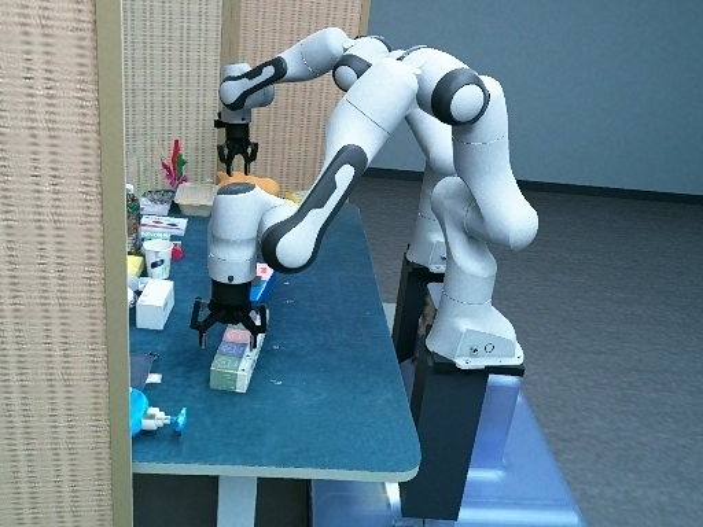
What depth does the camera see the blue pump bottle seen at x=153, y=415 at in m? Around 1.29 m.
Which is the more faraway one, the spot at x=518, y=384 or the colourful feathery decoration seen at x=176, y=159? That's the colourful feathery decoration seen at x=176, y=159.
whats closer to the camera the spot at x=291, y=36 or the white box seen at x=150, y=309 Should be the white box seen at x=150, y=309.
Tell me the distance from the viewpoint to the white paper cup seen at x=155, y=268. [m] Close to 1.87 m.
Given the spot at x=147, y=15 and the spot at x=537, y=494, return the one farther from the camera. The spot at x=147, y=15, by depth.
Which one's nearer, the spot at x=236, y=113 or the spot at x=4, y=100? That would be the spot at x=4, y=100.
Given 1 m, is the spot at x=538, y=465 nearer the camera than that? Return a boolean. False
